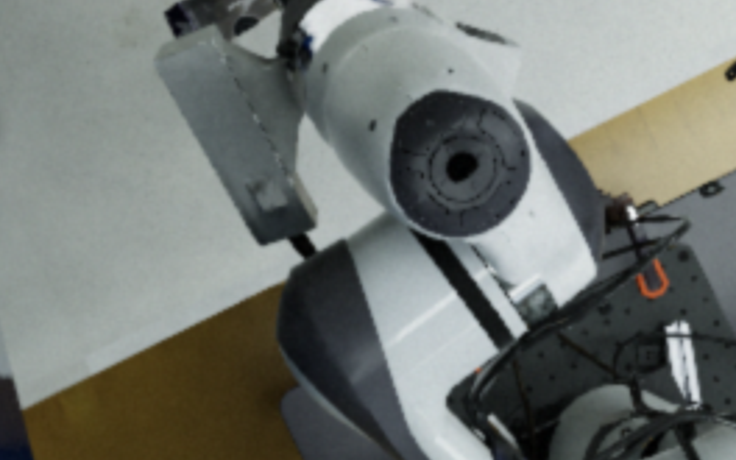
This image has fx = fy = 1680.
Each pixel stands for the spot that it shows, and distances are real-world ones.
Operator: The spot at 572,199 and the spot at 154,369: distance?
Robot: About 1.78 m apart.
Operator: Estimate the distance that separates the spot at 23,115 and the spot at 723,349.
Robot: Best guess: 0.75 m.
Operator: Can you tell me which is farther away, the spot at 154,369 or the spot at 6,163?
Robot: Looks like the spot at 154,369.
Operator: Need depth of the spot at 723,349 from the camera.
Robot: 1.74 m, roughly.
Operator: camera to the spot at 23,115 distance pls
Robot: Somewhere near 1.70 m.
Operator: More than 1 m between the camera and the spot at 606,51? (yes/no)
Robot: Yes
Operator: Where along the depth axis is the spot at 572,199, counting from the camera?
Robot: About 0.85 m.
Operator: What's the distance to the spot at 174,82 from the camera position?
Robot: I'd say 0.92 m.
